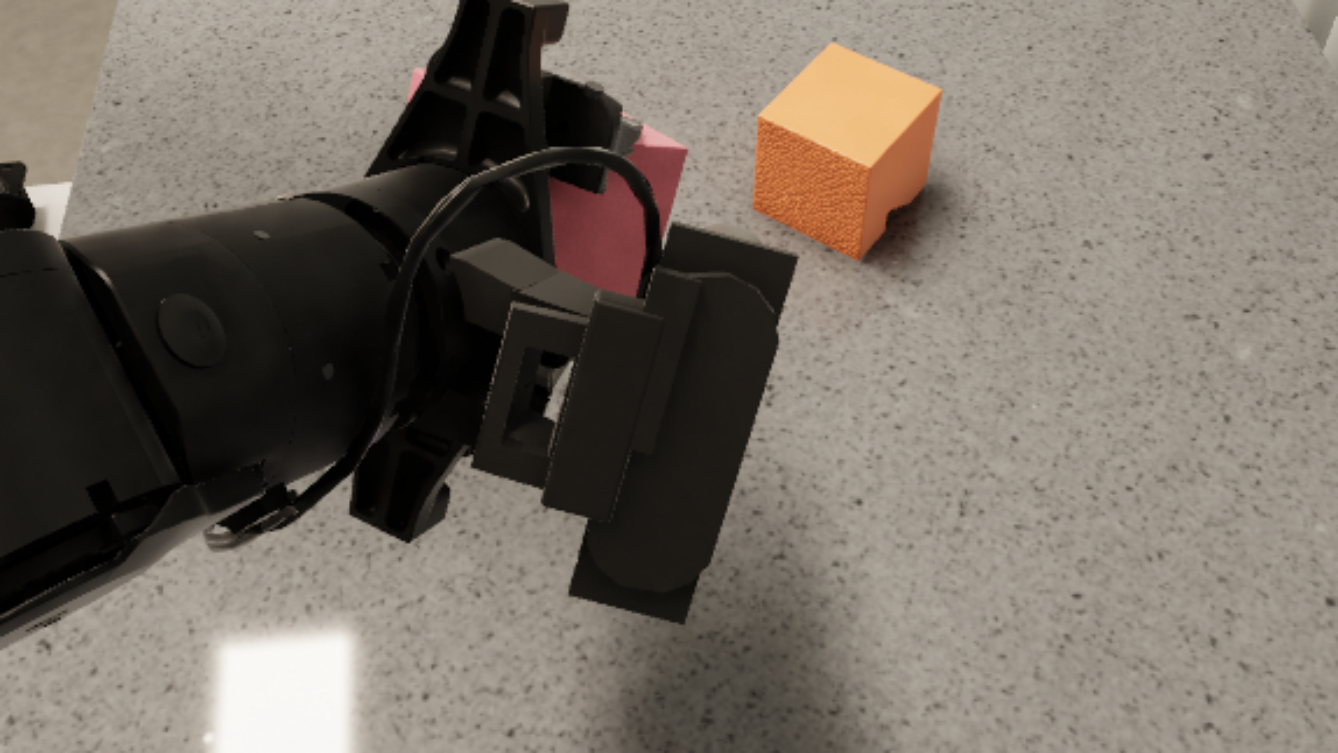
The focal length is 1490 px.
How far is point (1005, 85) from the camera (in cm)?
75.9
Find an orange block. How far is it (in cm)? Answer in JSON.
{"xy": [819, 143], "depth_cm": 64.9}
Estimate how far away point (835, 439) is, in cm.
61.8
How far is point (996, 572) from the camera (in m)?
0.575
